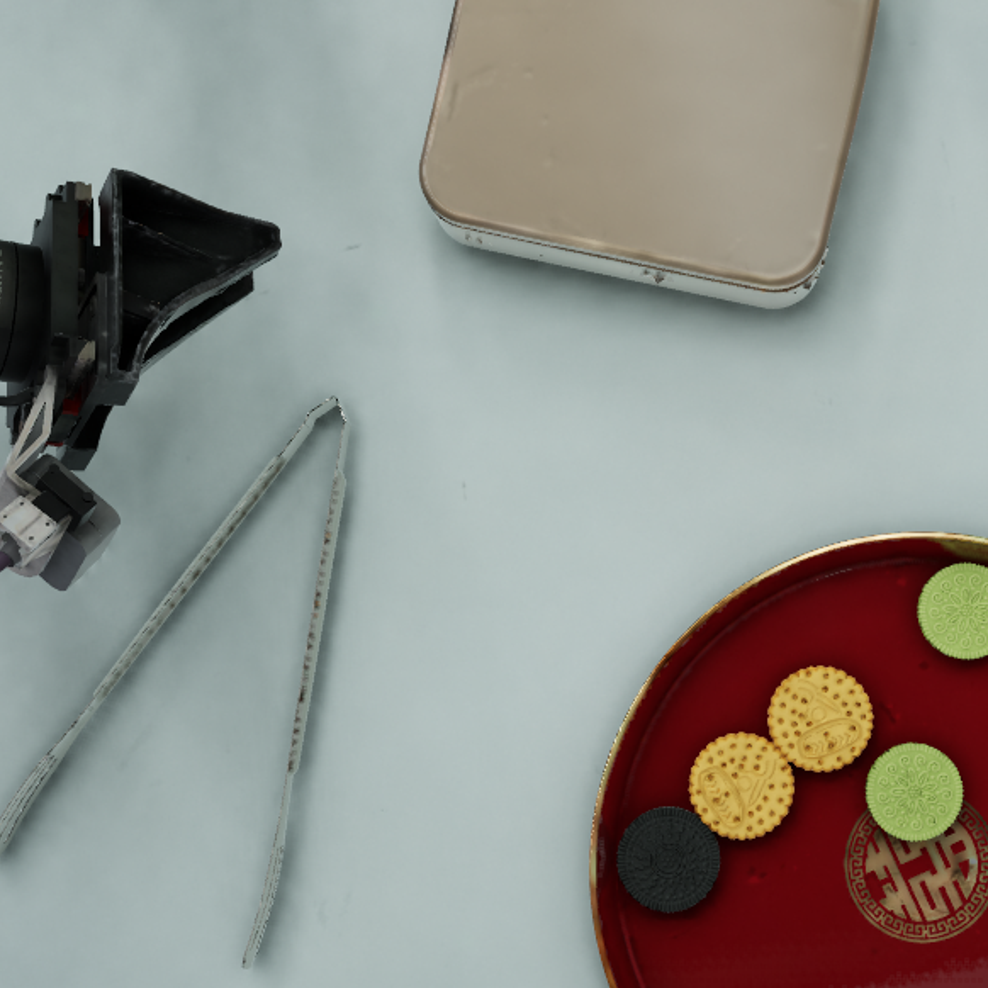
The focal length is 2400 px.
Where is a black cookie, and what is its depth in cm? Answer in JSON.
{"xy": [662, 864], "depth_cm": 109.4}
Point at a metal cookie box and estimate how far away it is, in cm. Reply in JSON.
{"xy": [600, 267], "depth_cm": 111.6}
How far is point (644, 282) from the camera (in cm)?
113.4
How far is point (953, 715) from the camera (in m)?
1.108
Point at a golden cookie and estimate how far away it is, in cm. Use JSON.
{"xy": [742, 785], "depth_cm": 109.5}
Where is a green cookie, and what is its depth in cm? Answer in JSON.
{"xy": [949, 606], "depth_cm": 110.5}
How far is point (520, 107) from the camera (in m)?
1.080
